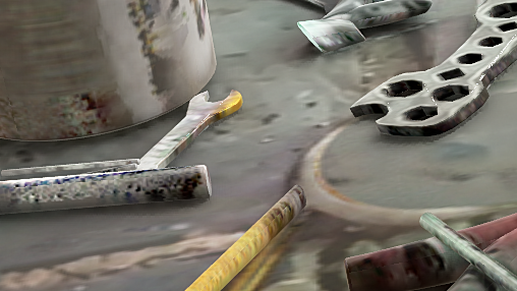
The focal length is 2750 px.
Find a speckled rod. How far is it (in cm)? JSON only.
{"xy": [150, 182], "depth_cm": 102.8}
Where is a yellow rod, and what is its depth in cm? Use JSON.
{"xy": [280, 217], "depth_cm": 98.4}
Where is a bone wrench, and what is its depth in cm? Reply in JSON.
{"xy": [458, 70], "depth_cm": 109.6}
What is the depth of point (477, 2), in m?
1.175
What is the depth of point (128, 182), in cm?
103.0
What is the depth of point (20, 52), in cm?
108.2
